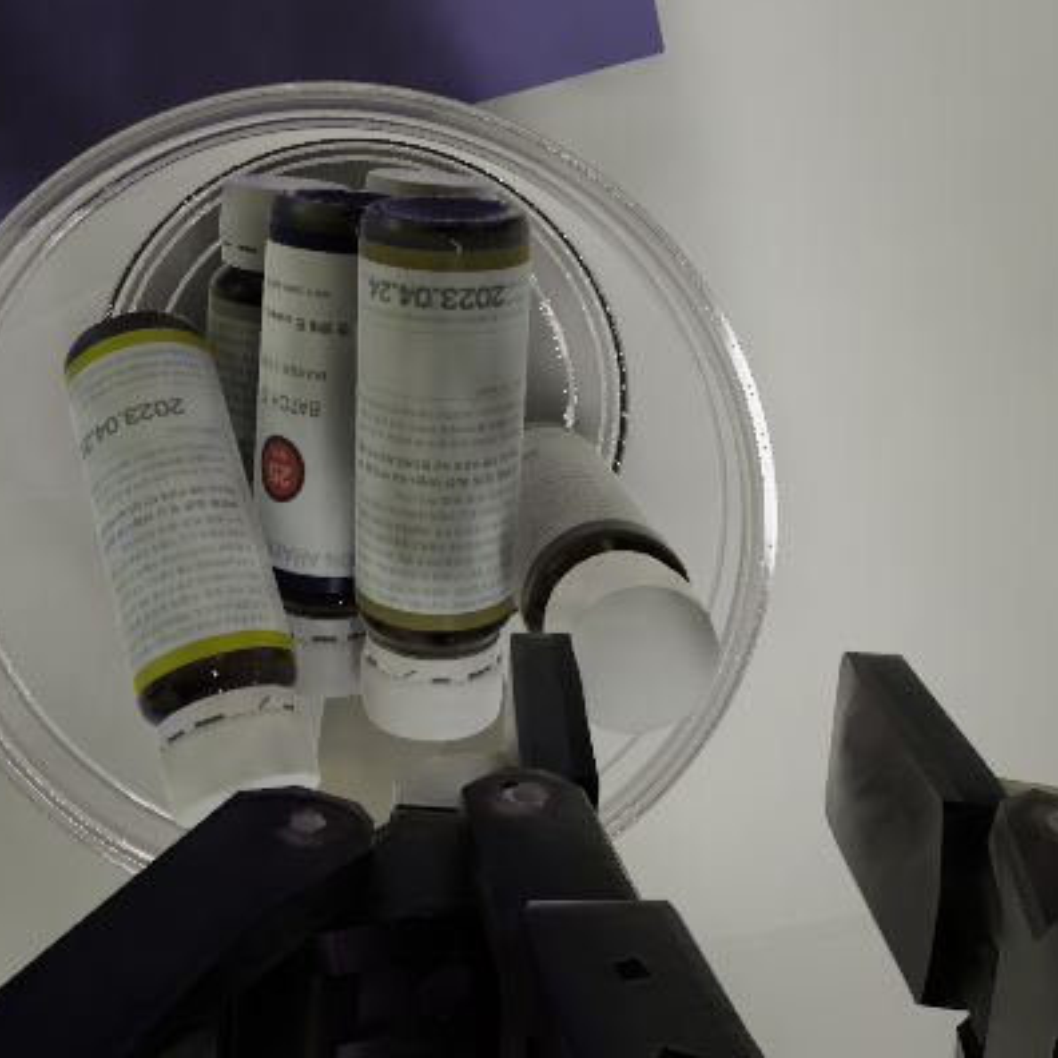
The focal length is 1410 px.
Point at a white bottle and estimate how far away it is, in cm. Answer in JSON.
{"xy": [201, 541], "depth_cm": 20.6}
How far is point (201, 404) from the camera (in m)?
0.220
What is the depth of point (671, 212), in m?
0.248
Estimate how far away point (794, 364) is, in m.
0.255
